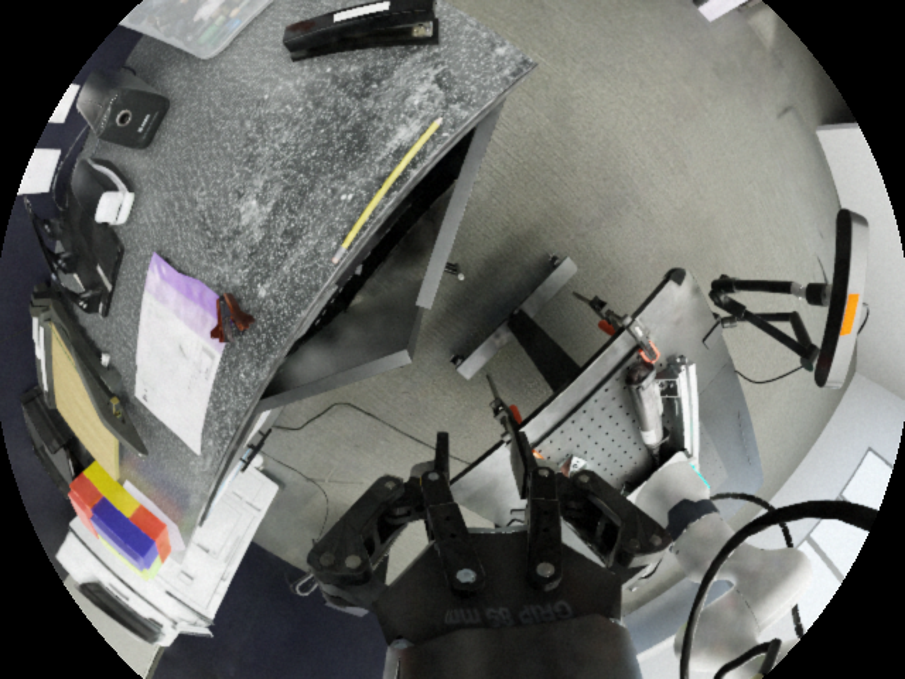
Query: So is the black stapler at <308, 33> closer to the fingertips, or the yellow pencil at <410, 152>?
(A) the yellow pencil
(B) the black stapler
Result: (A) the yellow pencil
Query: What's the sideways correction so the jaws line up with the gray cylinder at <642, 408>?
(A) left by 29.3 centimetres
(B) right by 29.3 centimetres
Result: (B) right by 29.3 centimetres
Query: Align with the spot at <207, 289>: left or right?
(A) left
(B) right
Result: (A) left
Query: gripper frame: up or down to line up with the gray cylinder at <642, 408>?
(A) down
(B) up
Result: (A) down
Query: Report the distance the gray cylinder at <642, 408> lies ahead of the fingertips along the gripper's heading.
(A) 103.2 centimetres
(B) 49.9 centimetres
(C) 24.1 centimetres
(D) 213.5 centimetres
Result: (C) 24.1 centimetres
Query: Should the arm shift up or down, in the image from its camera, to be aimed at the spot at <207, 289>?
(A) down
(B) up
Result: (B) up
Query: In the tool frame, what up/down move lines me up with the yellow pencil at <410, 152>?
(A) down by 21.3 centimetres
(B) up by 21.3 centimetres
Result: (B) up by 21.3 centimetres
